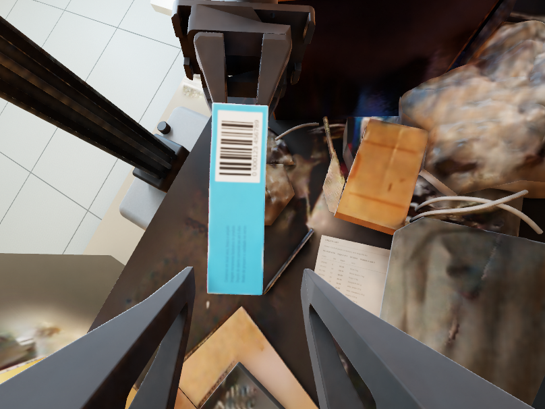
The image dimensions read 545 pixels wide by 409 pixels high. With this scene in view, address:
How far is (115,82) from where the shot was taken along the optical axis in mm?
1262

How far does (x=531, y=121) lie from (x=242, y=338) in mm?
519

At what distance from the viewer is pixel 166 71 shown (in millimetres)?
1226

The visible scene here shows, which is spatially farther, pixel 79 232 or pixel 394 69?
pixel 79 232

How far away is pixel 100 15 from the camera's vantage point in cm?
137.3

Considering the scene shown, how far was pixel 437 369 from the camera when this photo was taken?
0.054m

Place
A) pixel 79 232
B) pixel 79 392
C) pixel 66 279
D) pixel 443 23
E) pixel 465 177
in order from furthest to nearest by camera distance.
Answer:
pixel 79 232, pixel 66 279, pixel 465 177, pixel 443 23, pixel 79 392

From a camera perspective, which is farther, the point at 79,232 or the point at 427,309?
the point at 79,232

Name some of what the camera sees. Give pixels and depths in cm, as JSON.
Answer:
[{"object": "dark grey pen", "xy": [274, 281], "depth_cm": 49.4}, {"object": "gelatin box", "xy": [244, 166], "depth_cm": 11.9}, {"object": "orange-brown box", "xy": [382, 187], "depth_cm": 41.7}]

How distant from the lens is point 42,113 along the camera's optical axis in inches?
16.04

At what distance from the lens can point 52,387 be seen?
40 mm

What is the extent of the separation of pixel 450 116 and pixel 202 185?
0.444 m

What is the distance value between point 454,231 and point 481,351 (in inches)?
5.61

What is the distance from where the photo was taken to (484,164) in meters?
0.356

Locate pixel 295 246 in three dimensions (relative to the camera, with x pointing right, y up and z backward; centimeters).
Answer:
(4.0, -8.0, -51.0)

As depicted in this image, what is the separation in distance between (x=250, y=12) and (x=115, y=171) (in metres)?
1.221

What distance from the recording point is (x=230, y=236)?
11.8 cm

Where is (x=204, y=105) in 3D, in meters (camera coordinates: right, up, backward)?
(-0.320, 0.448, -1.155)
